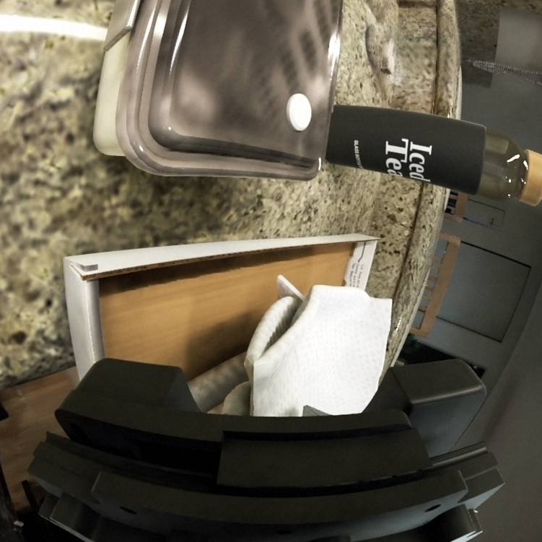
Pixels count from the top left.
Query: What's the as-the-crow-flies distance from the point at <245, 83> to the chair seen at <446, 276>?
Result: roughly 1196 millimetres
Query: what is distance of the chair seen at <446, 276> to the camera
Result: roughly 1004 millimetres
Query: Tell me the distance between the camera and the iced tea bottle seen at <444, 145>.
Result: roughly 184 millimetres
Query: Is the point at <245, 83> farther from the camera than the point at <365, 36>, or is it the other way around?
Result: the point at <365, 36>
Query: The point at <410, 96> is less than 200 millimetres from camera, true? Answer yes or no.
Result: no
